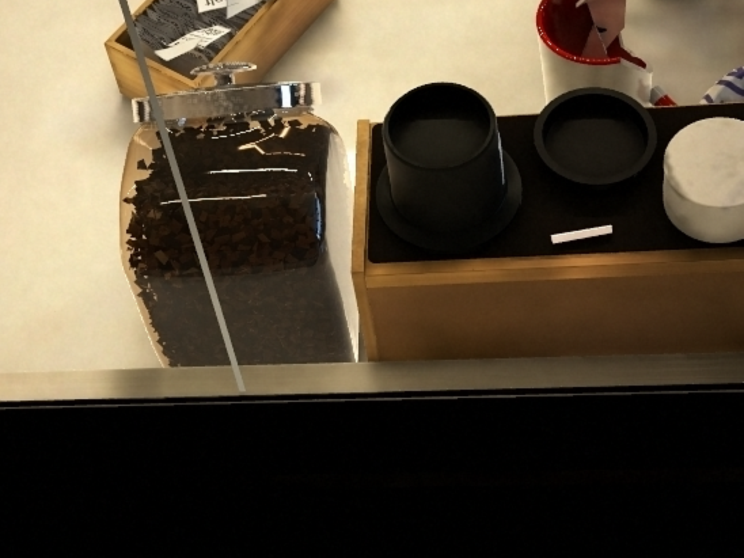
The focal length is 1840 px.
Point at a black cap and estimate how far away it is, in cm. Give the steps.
Location: (579, 133)
Opposite edges: (533, 138), (656, 138)
Size in the image = 656 - 533 = 123 px
Real size ≈ 7.4 cm
Depth = focal length · real size / size in the image = 1840 · 7.4 / 123 = 110.7 cm
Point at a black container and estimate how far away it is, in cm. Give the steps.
Location: (433, 131)
Opposite edges: (449, 82), (449, 253)
Size in the image = 253 - 82 = 171 px
Real size ≈ 10.2 cm
Depth = focal length · real size / size in the image = 1840 · 10.2 / 171 = 109.8 cm
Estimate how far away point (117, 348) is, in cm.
133.4
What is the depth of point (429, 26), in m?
1.477
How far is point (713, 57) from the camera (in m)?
1.421
